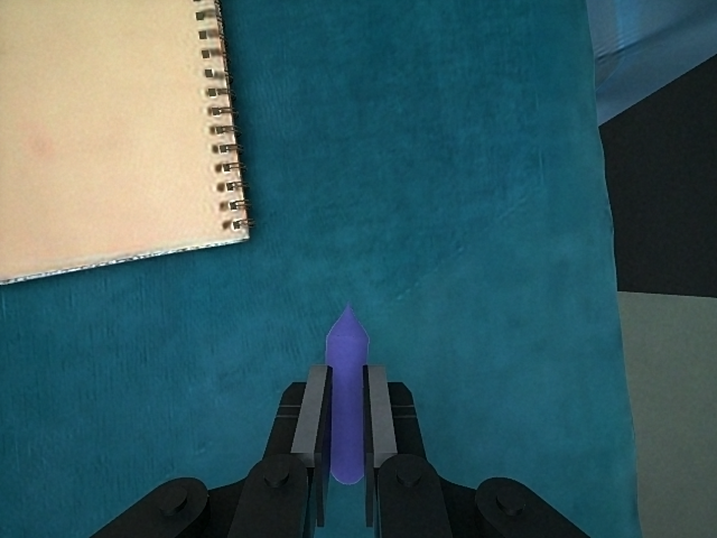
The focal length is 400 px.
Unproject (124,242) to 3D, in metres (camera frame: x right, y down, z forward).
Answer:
(-0.104, -0.012, 0.177)

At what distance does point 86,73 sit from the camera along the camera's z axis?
0.173 meters

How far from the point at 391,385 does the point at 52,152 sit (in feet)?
0.581

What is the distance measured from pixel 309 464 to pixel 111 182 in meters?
0.155

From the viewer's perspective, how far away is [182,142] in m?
0.174

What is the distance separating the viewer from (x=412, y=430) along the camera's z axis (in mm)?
97

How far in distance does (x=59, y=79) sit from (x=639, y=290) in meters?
0.368

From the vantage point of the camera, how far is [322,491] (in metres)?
0.089

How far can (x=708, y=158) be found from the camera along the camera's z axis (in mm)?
233

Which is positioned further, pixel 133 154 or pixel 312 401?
pixel 133 154

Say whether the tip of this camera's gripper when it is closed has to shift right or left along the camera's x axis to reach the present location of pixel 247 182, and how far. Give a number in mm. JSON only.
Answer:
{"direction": "left", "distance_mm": 46}

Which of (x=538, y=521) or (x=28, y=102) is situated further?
(x=28, y=102)

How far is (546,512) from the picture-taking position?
0.071 m

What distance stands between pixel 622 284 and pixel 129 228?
0.335 m

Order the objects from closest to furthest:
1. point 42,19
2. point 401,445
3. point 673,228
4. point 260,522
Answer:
point 260,522 → point 401,445 → point 42,19 → point 673,228

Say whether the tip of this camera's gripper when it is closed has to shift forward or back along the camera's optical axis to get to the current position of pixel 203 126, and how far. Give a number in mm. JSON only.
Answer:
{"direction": "forward", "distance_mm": 56}

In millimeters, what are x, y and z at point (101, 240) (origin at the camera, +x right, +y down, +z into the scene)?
(-114, -13, 176)

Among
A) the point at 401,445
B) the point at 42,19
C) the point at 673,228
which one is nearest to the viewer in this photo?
the point at 401,445

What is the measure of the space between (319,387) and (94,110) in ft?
0.525

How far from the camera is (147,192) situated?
176 millimetres

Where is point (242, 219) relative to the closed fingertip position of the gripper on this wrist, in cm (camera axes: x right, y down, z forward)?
(-4.8, -6.2, 5.9)

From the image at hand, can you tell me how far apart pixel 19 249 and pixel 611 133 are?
39.7cm

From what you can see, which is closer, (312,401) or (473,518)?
(473,518)

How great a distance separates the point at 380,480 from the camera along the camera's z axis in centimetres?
7.8

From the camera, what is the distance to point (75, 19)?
172 millimetres

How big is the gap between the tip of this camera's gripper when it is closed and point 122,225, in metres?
0.131

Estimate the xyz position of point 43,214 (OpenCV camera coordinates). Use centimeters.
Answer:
(-13.9, -2.4, 17.5)
